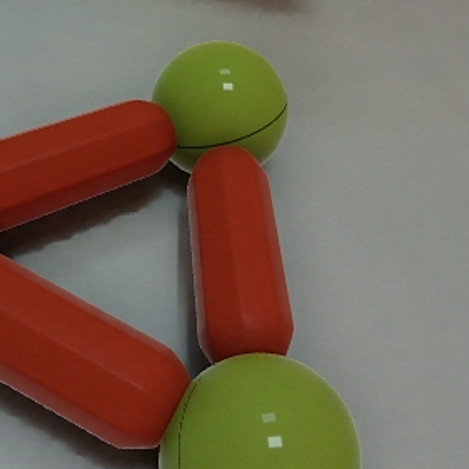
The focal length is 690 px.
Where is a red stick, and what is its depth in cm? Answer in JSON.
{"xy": [17, 174], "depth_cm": 13.5}
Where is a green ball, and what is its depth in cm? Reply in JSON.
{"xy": [274, 424], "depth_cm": 10.5}
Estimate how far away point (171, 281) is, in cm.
15.7
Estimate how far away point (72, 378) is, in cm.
11.3
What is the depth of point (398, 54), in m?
0.237
